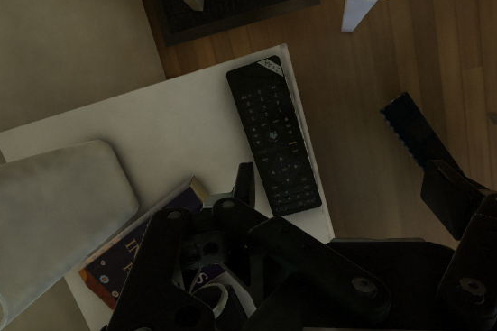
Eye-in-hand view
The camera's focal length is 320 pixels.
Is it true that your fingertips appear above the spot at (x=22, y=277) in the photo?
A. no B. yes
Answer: B. yes
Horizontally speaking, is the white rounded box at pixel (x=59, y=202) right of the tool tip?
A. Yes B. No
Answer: B. No
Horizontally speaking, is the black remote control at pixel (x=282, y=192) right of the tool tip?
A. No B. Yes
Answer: A. No
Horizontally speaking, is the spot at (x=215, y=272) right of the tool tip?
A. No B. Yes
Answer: A. No
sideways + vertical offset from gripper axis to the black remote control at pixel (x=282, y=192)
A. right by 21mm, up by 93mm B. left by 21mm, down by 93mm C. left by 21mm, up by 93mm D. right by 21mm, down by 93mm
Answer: B. left by 21mm, down by 93mm
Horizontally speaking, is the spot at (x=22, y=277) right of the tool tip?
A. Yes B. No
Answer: B. No
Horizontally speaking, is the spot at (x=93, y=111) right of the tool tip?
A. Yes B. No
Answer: B. No
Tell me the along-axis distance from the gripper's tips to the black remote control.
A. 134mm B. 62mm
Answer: A. 134mm
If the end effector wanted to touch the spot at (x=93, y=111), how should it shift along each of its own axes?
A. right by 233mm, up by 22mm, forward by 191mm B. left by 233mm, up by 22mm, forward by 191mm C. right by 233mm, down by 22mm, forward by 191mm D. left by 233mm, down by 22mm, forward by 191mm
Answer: D. left by 233mm, down by 22mm, forward by 191mm
